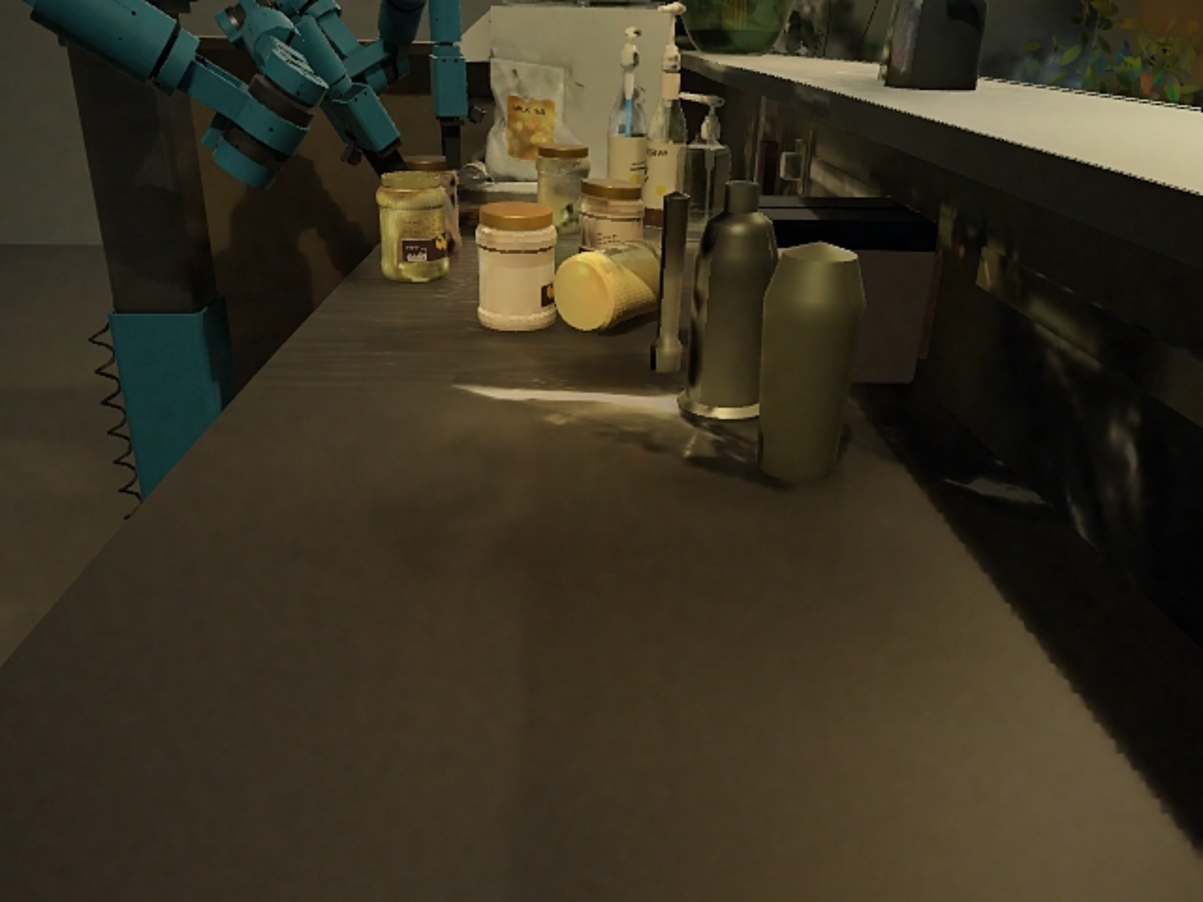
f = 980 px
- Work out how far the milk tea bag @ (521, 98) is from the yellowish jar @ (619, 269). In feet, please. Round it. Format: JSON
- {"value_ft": 3}
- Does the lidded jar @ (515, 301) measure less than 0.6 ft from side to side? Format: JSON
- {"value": true}
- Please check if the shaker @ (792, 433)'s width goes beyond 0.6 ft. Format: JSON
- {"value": false}
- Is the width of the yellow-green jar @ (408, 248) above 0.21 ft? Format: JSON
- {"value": true}
